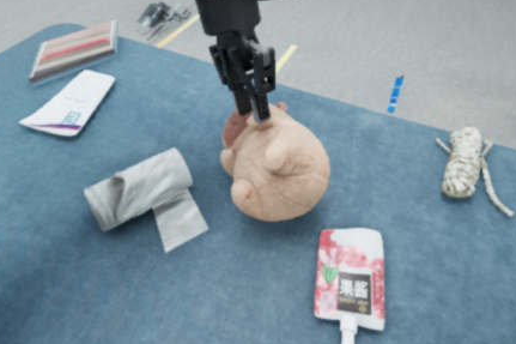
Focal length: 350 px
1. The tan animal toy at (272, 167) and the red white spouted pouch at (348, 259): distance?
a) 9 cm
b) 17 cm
b) 17 cm
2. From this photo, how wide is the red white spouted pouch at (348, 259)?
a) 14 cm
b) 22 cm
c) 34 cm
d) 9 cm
d) 9 cm
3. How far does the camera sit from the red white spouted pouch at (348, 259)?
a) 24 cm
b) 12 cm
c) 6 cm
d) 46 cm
d) 46 cm
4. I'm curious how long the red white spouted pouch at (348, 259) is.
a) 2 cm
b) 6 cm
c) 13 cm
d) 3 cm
c) 13 cm
